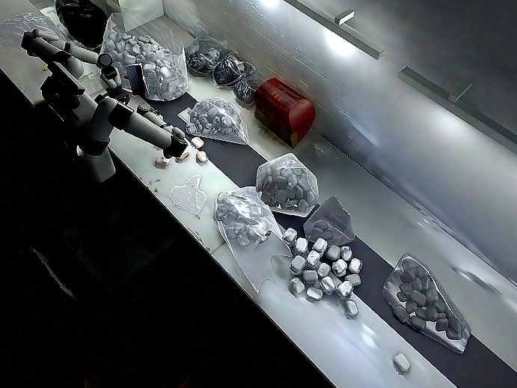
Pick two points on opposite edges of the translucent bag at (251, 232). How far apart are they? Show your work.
Actual size ~ 44.6 cm
Edges: (230, 190), (276, 283)
Size in pixels = sqrt((276 - 230)**2 + (283 - 190)**2) = 104 px
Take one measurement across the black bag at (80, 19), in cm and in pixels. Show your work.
Actual size ~ 23.5 cm
Edges: (69, 33), (94, 3)
Size in pixels = sqrt((94 - 69)**2 + (33 - 3)**2) = 39 px
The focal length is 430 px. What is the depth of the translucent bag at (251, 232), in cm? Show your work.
Distance = focal length * actual size / size in pixels = 430 * 44.6 / 104 = 184.4 cm
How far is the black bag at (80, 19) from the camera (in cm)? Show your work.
Distance = focal length * actual size / size in pixels = 430 * 23.5 / 39 = 259.1 cm
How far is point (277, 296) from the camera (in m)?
1.70
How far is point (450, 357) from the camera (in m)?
1.62
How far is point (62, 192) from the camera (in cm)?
176.0
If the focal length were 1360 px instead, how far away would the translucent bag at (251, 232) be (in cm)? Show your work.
Distance = focal length * actual size / size in pixels = 1360 * 44.6 / 104 = 583.2 cm
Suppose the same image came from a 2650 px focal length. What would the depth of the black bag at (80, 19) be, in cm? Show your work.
Distance = focal length * actual size / size in pixels = 2650 * 23.5 / 39 = 1596.8 cm
